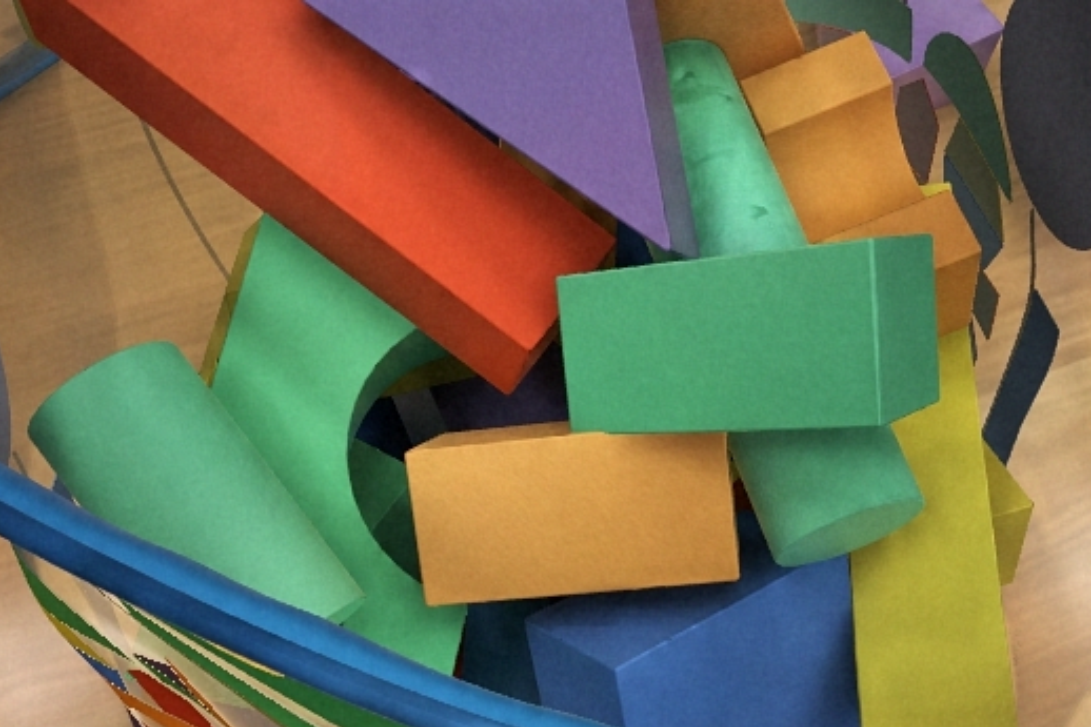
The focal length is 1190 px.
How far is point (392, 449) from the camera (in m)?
0.402
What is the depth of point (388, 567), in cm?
29.0
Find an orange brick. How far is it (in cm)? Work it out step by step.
Position in the image: (624, 508)
Edge pixels: (413, 520), (732, 494)
Apparent size = sqrt((732 - 413)**2 + (520 - 494)**2) = 320 px
Real size ~ 7.4 cm
Distance from the camera = focal length * real size / apparent size = 1190 * 7.4 / 320 = 27.5 cm
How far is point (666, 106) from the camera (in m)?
0.273
